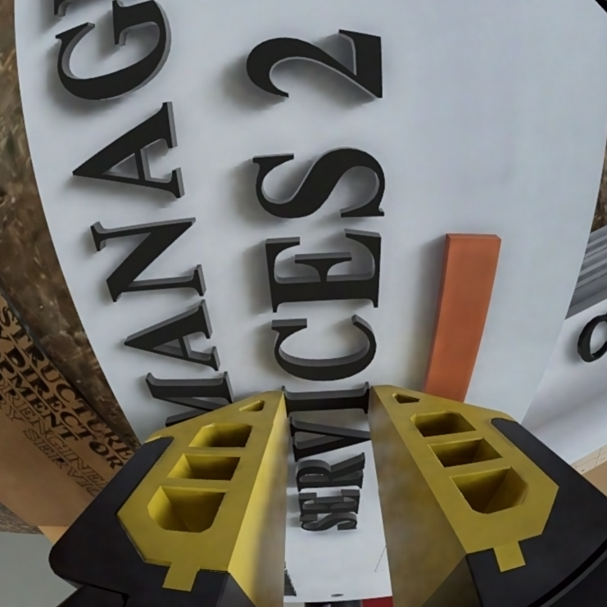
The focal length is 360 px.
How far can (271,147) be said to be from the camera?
63 millimetres

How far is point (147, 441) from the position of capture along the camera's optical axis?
0.07 metres

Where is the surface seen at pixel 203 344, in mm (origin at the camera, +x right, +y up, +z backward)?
(-24, -10, -86)

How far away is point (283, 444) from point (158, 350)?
1.54 inches

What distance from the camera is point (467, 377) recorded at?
3.48 inches

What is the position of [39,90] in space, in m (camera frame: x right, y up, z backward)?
(-0.055, 0.045, -0.053)

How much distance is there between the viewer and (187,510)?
0.05m

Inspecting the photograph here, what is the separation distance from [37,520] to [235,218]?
51.3 cm

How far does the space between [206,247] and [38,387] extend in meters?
0.22

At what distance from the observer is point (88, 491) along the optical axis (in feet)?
0.88

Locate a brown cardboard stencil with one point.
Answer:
[2,396]

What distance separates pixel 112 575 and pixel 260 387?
0.212 feet

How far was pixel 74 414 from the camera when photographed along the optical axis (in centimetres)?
21.4

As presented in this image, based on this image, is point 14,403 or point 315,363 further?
point 14,403

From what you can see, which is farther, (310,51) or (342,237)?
(342,237)

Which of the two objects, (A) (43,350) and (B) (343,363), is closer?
(B) (343,363)

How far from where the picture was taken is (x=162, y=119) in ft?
0.19

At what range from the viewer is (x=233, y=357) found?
8.8 centimetres
